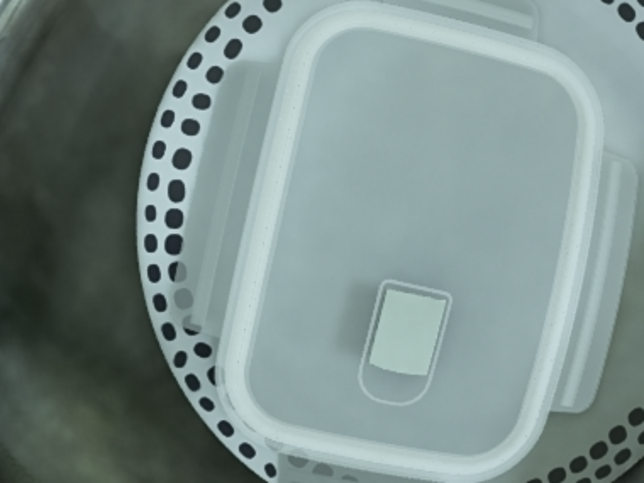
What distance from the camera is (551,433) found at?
182mm

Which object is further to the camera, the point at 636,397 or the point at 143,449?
the point at 143,449

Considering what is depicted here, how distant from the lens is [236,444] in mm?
182

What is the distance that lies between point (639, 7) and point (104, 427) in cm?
30.8

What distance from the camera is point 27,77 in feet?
0.681

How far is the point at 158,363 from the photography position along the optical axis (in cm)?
20.5

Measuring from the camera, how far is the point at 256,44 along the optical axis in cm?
18.4

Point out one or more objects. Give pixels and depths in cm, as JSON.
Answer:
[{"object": "translucent lid", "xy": [377, 346], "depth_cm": 17.6}]

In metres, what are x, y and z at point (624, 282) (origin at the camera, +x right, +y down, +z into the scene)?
(0.131, 0.019, 0.184)

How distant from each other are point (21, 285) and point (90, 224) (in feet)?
0.172

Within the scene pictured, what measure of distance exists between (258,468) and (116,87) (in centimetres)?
17.9

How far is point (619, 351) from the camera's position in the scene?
0.182 meters

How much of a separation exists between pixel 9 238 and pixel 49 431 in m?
0.098

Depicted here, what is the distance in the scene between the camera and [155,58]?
204 millimetres

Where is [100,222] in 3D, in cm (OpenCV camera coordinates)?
(-10.0, -0.8, 20.6)

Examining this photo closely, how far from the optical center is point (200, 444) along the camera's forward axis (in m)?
0.203
